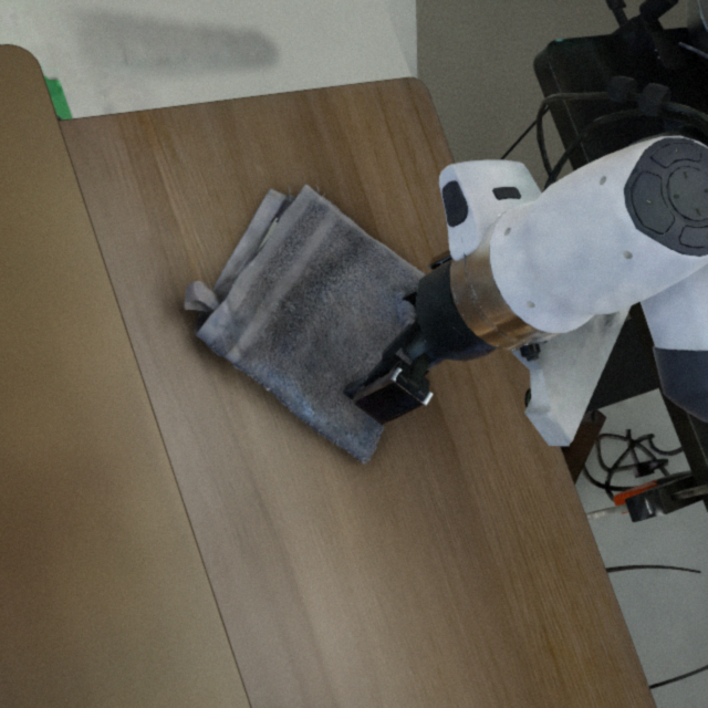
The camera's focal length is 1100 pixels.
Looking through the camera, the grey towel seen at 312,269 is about 34.5 inches away.
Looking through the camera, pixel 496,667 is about 34.7 inches away.
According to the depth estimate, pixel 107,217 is 32.6 inches from the camera.
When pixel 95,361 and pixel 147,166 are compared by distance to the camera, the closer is pixel 95,361.
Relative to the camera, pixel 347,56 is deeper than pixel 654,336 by 46.4 inches.
